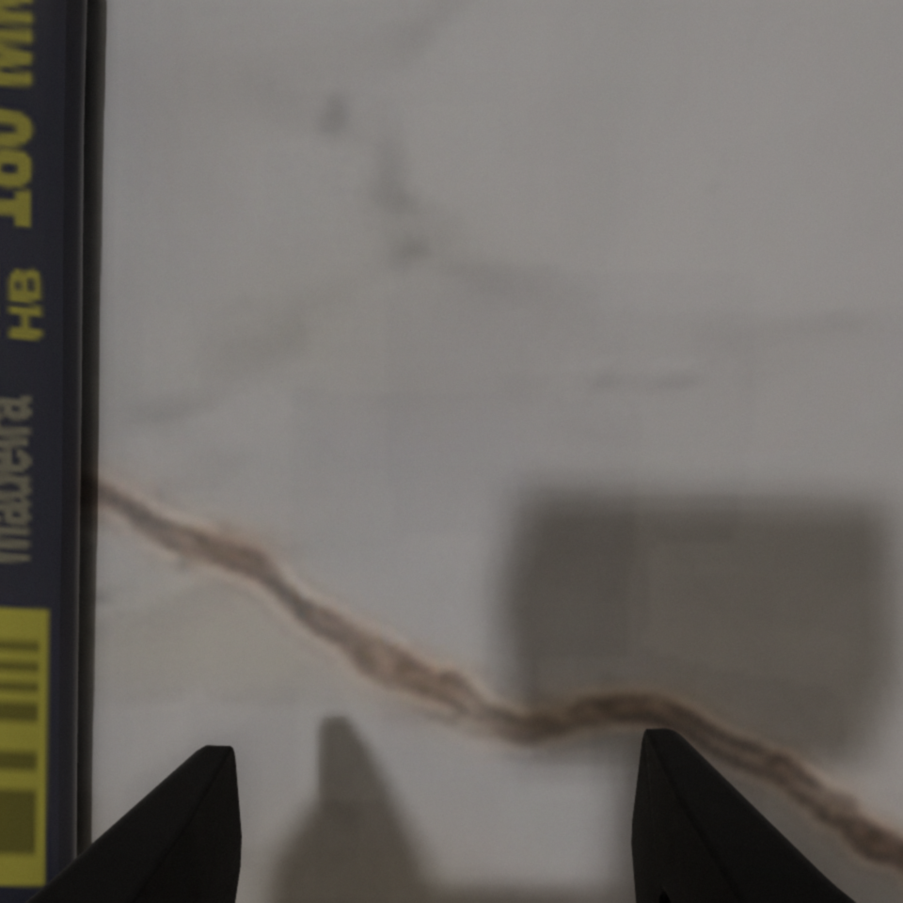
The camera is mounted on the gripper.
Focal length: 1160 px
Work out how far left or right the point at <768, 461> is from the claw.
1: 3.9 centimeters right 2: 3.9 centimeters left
1
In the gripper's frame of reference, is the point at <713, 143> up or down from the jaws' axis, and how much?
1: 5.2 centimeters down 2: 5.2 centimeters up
2
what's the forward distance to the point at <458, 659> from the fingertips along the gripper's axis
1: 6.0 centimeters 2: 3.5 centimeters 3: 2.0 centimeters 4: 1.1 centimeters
2
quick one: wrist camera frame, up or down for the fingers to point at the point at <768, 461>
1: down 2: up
2
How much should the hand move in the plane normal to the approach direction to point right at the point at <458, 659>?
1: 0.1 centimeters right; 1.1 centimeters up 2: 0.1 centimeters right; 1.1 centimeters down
2
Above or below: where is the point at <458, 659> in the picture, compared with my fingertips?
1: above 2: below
1
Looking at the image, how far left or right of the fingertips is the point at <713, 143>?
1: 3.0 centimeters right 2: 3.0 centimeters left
1
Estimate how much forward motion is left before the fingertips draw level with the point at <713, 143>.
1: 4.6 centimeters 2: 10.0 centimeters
1
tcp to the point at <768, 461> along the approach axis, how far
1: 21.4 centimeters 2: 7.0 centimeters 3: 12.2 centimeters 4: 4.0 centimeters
4
